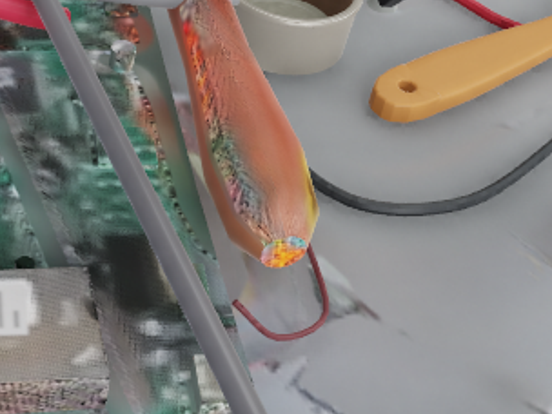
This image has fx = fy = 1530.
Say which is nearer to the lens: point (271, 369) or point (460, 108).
point (271, 369)
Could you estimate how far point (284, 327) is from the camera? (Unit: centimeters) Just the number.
39.7
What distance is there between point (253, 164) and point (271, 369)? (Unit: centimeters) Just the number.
5.2
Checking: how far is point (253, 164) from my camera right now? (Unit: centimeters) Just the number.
38.3
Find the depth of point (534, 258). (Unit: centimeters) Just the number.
43.5
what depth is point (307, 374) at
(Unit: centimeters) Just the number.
38.5
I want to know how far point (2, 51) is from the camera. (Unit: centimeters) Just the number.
43.6
